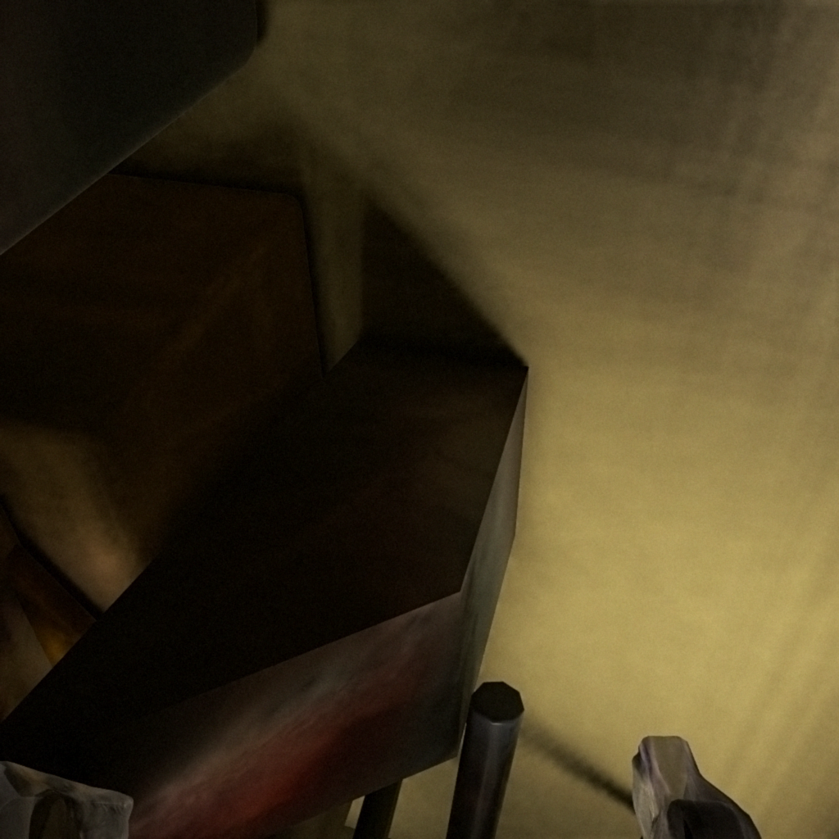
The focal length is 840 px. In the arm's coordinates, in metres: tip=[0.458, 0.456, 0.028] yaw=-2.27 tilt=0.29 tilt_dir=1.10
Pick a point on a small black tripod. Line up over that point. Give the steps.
Small black tripod: at (482, 809)
Where the gripper would land: (512, 310)
Gap right in the picture ≈ 0.016 m (as if seen from straight overhead; perspective puts the point's pixel left of the landing spot)
Gap up in the picture ≈ -0.056 m
Picture right, in the arm's axes = (cos(yaw), sin(yaw)) = (cos(-2.27), sin(-2.27)) = (-0.644, -0.765)
Picture up, in the arm's axes = (-sin(yaw), cos(yaw)) = (0.765, -0.644)
Move = gap right × picture right + gap up × picture up = 0.016 × (-0.644, -0.765) + (-0.056) × (0.765, -0.644) = (-0.053, 0.024) m
Target = tip + move = (0.458, 0.456) + (-0.053, 0.024) = (0.405, 0.480) m
Length of the move = √((-0.053)² + 0.024²) = 0.058 m
Already lined up (within 0.02 m)? 0.058 ≥ 0.02, so no
